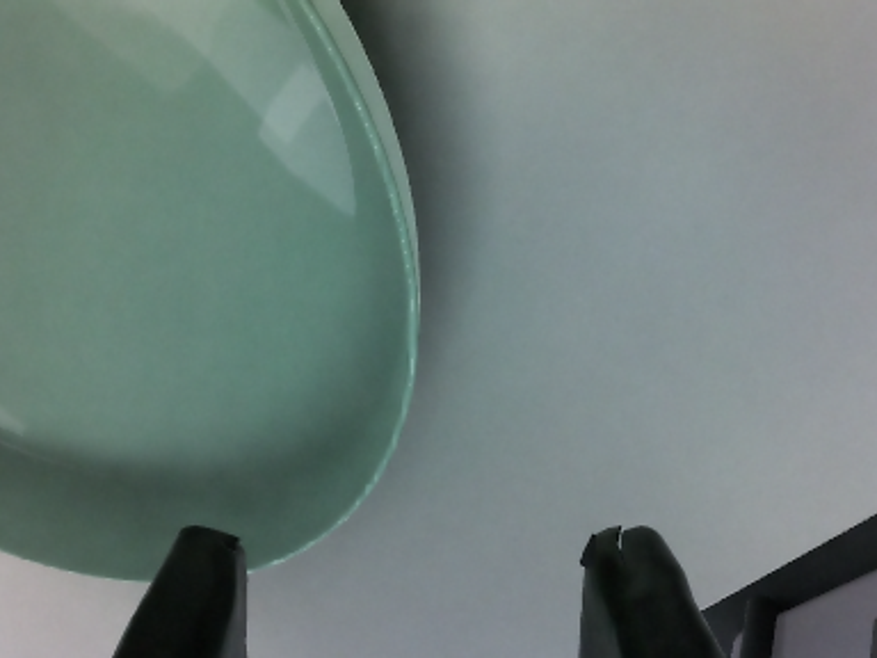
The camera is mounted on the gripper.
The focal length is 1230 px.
Input: Determine whether the spot at (444, 220) is within 3.9 centimetres of the end-effector fingertips. Answer yes or no.
Output: No
